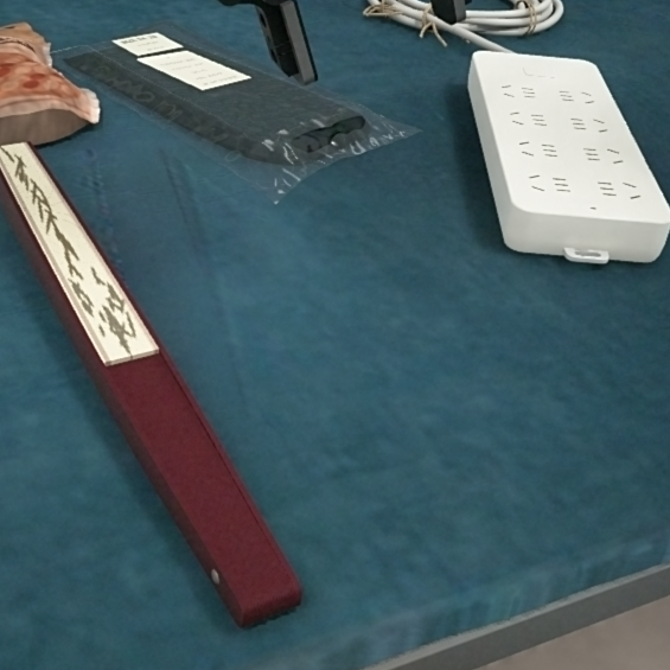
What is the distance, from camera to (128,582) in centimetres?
34.8

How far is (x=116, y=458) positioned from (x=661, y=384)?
0.833 ft

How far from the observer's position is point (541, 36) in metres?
0.840

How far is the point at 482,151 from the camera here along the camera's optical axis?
0.652 metres

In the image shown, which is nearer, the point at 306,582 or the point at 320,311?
the point at 306,582

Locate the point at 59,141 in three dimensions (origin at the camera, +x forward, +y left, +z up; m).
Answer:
(0.608, 0.170, 0.119)

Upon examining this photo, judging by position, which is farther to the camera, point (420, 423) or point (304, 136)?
point (304, 136)

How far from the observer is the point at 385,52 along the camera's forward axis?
77.7cm

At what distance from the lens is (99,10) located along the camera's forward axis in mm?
794

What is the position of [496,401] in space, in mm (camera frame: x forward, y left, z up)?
(447, -73, -30)

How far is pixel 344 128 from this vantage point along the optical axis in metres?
0.631

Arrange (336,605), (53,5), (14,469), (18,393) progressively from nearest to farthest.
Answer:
(336,605) < (14,469) < (18,393) < (53,5)

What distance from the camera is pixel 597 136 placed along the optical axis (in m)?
0.616

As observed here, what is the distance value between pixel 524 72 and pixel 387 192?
6.66 inches

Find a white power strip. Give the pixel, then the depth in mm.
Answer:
(563,196), 549 mm

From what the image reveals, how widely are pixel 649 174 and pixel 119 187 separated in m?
0.309

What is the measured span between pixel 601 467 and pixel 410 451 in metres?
0.081

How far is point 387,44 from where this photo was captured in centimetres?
79.2
